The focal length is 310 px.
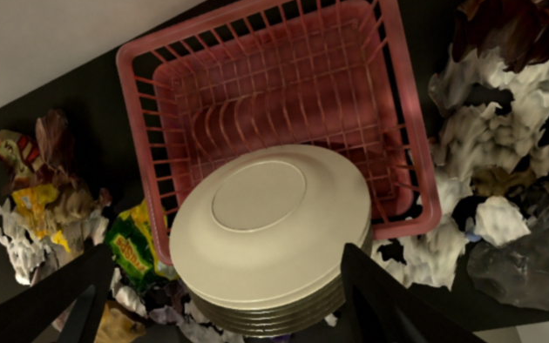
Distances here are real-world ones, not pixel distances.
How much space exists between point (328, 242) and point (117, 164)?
1.421ft

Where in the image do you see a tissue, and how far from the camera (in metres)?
[519, 140], 0.407 metres

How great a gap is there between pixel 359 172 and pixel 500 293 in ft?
0.860

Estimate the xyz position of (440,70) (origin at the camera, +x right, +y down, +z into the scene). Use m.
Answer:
(0.226, -0.138, 0.440)

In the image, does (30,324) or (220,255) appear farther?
(220,255)

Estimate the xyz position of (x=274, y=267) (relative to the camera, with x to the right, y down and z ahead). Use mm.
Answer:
(-1, 92, 296)

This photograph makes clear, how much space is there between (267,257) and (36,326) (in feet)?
0.779

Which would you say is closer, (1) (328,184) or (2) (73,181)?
(1) (328,184)

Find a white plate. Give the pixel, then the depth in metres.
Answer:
(271,238), 0.310 metres

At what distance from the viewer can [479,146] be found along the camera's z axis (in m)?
0.418

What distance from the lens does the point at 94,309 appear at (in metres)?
0.103

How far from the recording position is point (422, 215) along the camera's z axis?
0.356 m

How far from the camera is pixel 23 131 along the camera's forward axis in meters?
0.594

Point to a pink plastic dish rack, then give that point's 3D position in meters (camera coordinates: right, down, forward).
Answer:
(412, 123), at (0.146, -0.052, 0.341)

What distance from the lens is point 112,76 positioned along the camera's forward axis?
0.545 metres

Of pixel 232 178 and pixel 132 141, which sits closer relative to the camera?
pixel 232 178

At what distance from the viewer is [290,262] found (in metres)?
0.296

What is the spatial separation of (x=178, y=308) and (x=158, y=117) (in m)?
0.333

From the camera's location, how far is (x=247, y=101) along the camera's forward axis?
494 millimetres

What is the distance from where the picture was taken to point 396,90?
0.452 metres
